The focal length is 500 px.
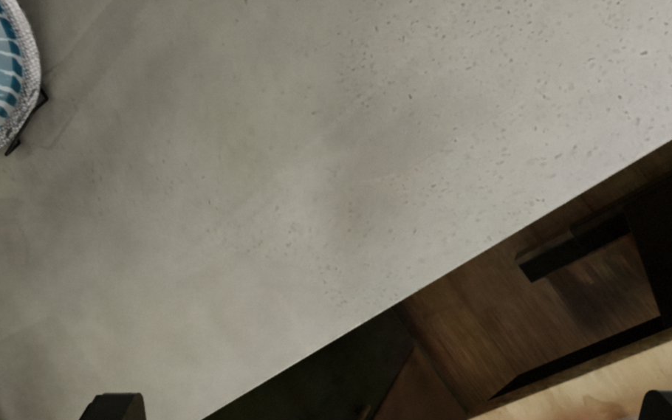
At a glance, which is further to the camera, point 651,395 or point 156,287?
point 156,287

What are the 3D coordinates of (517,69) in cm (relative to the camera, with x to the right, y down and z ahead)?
(13.7, -10.7, 37.6)

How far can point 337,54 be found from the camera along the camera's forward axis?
43.3 cm

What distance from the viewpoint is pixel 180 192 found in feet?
1.802

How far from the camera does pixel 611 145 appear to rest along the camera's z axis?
363 millimetres

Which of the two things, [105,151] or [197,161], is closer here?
[197,161]

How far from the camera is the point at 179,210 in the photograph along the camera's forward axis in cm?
55.7

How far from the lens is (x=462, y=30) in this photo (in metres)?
0.386

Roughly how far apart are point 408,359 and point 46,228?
92.0 cm

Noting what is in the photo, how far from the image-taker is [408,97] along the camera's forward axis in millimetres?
416

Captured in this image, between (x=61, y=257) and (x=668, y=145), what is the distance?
1221 mm

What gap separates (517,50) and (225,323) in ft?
1.351

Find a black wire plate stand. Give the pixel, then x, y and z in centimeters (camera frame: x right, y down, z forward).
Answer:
(13,145), at (-39.7, -7.9, 60.6)

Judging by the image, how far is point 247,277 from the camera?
1.766 feet

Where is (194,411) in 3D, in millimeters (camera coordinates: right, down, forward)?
(-179, 255, 629)

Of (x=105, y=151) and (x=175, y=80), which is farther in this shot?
(x=105, y=151)

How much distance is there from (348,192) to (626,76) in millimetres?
234

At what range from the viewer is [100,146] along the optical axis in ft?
1.918
